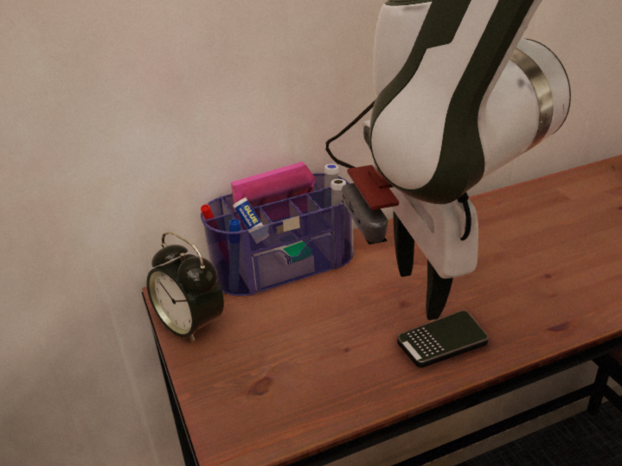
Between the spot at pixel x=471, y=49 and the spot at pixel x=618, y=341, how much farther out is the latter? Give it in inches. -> It's 15.4in deeper.
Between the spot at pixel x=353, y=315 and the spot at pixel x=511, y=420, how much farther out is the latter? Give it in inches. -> It's 24.4in deeper.
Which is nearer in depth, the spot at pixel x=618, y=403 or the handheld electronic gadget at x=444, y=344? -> It looks like the handheld electronic gadget at x=444, y=344 is nearer.
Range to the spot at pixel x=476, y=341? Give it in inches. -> Looks like 30.6in.
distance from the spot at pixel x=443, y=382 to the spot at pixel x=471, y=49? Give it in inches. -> Straight line: 17.3in.
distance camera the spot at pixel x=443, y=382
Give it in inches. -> Around 29.1in.
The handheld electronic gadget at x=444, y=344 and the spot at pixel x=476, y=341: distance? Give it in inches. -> About 1.5in.
